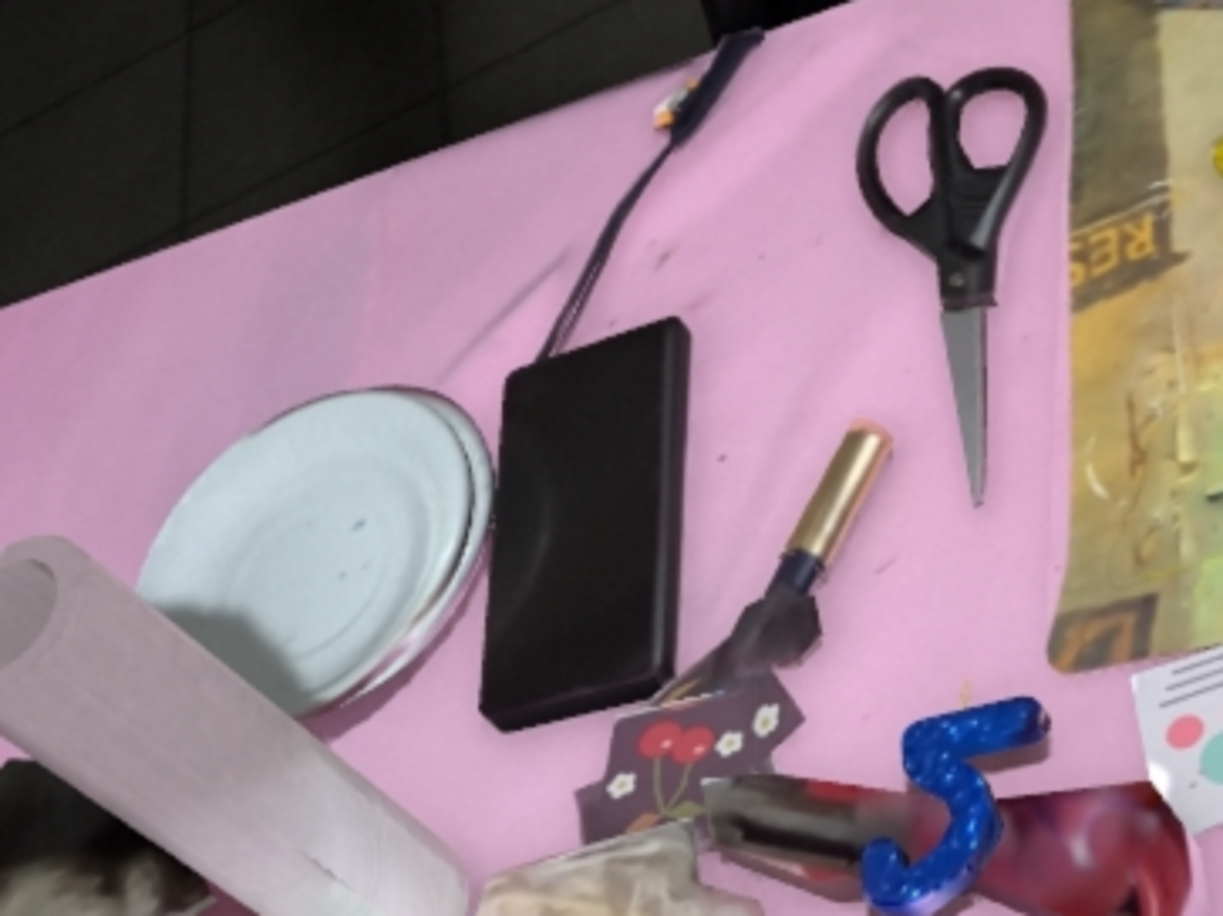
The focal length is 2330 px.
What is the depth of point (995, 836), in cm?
69.9
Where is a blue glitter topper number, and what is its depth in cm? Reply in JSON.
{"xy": [928, 880], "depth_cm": 69.5}
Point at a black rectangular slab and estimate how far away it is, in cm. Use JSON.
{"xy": [577, 446], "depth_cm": 89.2}
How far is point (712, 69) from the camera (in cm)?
98.1
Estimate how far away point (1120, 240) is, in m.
0.825
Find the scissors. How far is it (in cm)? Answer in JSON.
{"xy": [985, 213], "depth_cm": 85.5}
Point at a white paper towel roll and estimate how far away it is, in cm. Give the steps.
Position in the image: (99, 708)
Opposite edges: (151, 841), (256, 690)
Span in the image = √((256 - 151)² + (841 - 690)²) = 184 px
True span ≈ 5.8 cm
Distance from the camera = focal length · true span / span in the image = 2330 · 5.8 / 184 = 73.4 cm
